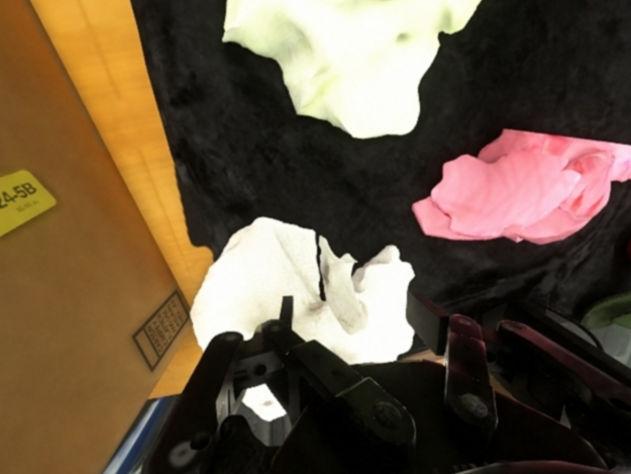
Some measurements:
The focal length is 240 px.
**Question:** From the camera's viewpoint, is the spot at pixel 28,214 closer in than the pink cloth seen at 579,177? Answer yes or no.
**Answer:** yes

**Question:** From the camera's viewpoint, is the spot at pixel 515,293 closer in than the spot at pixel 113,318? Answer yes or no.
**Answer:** no

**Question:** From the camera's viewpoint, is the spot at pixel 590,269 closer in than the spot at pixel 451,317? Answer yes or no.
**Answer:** no

